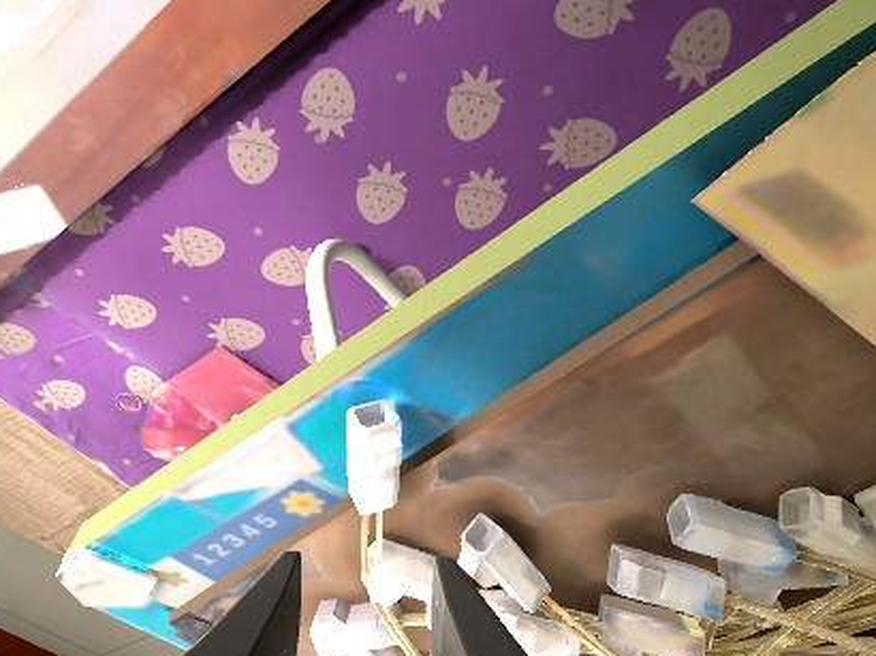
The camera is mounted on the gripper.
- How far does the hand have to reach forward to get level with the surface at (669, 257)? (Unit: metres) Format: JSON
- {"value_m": 0.029}
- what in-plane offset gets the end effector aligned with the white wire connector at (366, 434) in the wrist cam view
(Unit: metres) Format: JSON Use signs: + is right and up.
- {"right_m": -0.001, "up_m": 0.011}
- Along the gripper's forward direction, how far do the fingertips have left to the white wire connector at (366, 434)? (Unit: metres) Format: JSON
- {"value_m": 0.030}
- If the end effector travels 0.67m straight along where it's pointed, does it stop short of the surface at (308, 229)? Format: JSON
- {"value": false}
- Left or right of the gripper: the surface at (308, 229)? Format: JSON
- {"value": "left"}
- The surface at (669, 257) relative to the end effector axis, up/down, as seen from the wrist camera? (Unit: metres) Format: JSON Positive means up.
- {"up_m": 0.052}
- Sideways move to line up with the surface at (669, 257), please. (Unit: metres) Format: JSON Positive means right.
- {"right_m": 0.060}
